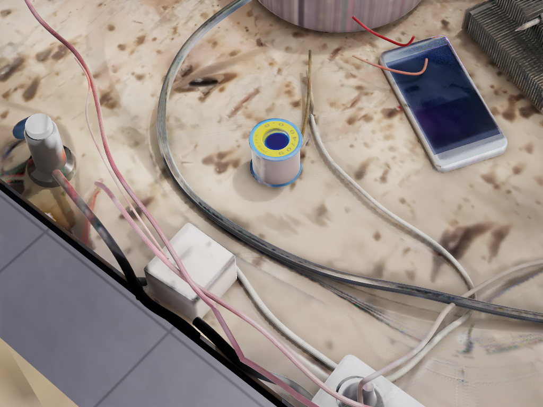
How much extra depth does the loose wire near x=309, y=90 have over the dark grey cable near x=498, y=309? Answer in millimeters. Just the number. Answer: 138
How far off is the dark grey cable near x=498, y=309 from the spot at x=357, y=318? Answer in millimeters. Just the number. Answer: 117
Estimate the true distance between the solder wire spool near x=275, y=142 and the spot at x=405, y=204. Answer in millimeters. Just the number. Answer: 132
